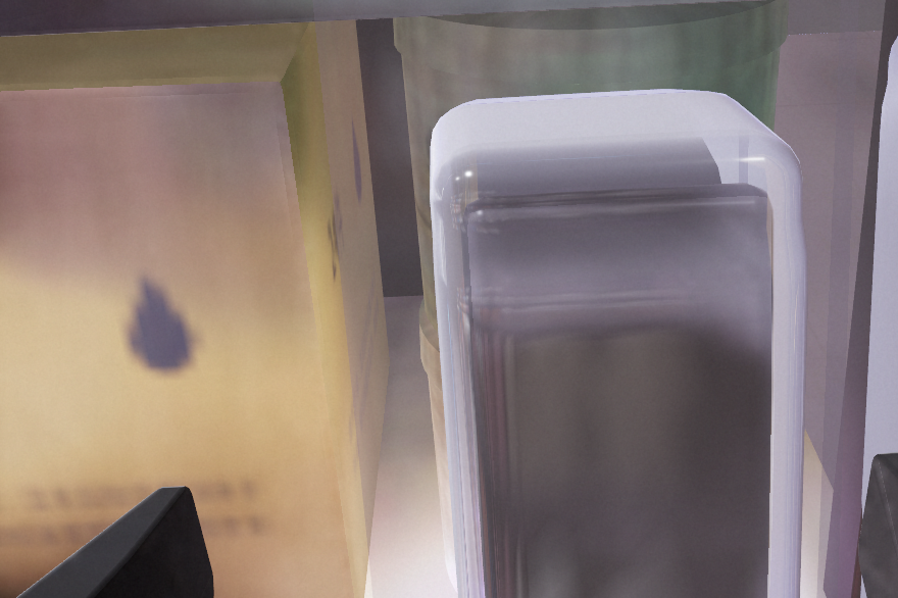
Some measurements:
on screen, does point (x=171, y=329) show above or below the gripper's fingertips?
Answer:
above
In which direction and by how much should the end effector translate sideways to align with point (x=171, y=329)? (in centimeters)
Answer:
10.4 cm left
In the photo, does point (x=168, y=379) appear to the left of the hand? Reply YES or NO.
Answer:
YES
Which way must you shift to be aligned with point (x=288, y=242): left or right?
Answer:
left
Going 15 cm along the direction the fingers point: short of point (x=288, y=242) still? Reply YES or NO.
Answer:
YES
